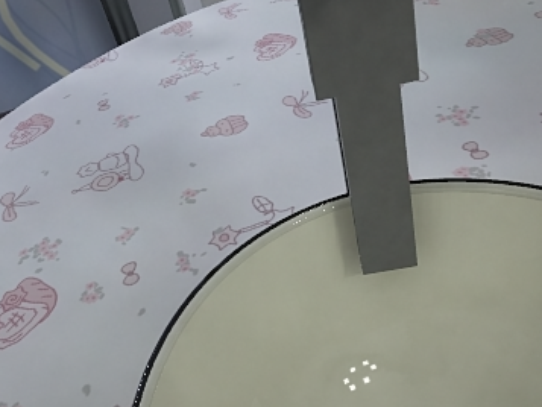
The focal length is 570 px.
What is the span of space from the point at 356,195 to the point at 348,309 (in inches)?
1.48

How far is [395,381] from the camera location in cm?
15.3

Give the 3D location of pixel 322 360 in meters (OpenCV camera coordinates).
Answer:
(0.014, 0.042, 0.151)

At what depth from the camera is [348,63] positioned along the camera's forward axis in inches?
4.57

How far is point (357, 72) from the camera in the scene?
0.12m

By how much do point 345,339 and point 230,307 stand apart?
0.04 m

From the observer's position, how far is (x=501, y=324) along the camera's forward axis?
0.487ft

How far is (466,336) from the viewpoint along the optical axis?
0.15m

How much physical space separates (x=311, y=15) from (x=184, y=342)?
0.07m

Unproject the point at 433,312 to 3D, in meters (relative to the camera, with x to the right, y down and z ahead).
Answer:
(0.044, 0.029, 0.154)

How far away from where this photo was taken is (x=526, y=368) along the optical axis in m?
0.14

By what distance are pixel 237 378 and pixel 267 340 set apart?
0.50 inches

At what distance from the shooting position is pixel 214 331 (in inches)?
5.05

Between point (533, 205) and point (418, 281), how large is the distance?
0.115 ft

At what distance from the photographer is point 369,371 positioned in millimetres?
153

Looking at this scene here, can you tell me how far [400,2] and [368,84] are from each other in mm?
17

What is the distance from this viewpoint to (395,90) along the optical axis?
0.390 ft

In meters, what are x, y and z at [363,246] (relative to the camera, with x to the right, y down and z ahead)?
(0.022, 0.011, 0.137)
